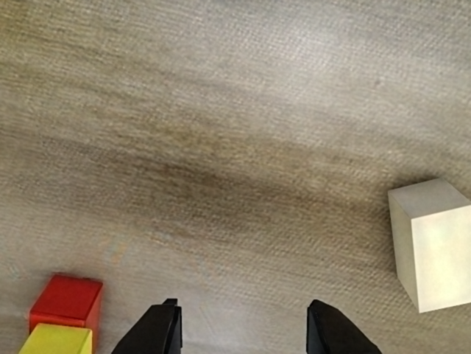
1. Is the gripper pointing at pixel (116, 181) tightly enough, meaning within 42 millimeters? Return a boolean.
False
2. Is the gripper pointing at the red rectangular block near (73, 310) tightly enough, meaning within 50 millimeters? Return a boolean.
False
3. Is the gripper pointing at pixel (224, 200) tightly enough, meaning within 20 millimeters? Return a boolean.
False
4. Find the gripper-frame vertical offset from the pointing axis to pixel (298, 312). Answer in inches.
The up/down offset of pixel (298, 312) from the tool axis, in the end effector's frame, is 1.5 inches down.
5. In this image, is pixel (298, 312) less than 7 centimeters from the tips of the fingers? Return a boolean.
False
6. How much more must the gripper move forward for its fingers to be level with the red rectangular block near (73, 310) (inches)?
Roughly 1.9 inches ahead of the tips.
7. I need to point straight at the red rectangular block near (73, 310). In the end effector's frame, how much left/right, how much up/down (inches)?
Move the gripper 3.6 inches left and 0.7 inches down.
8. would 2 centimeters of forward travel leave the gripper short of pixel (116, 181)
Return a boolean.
True
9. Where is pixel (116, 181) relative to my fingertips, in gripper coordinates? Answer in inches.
In the gripper frame, the offset from the fingertips to pixel (116, 181) is 2.6 inches left, 2.0 inches up and 2.1 inches forward.
